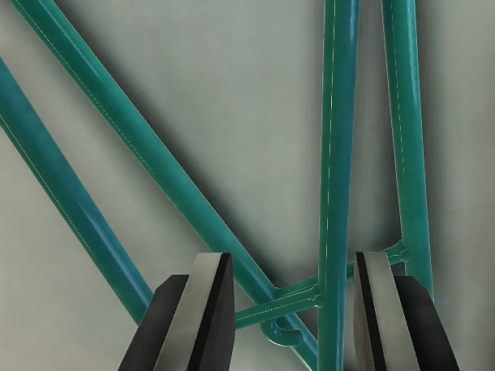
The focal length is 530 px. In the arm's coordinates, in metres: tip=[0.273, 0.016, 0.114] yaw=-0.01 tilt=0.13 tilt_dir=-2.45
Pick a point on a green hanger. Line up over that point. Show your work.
Green hanger: pixel (339, 53)
Spot straight below the gripper: (319, 162)
Error right in the picture ≈ 0.007 m
Error up in the picture ≈ 0.041 m
Picture right, in the arm's axes = (cos(yaw), sin(yaw)) = (cos(-0.01), sin(-0.01)) = (1.000, -0.010)
Picture up, in the arm's axes = (-sin(yaw), cos(yaw)) = (0.010, 1.000)
Move = error right · picture right + error up · picture up = 0.007 · (1.000, -0.010) + 0.041 · (0.010, 1.000) = (0.007, 0.041) m
Goal = tip + move = (0.273, 0.016) + (0.007, 0.041) = (0.280, 0.057) m
Distance to move = √(0.007² + 0.041²) = 0.042 m
Lined up before moving (within 0.02 m)? 0.042 ≥ 0.02, so no
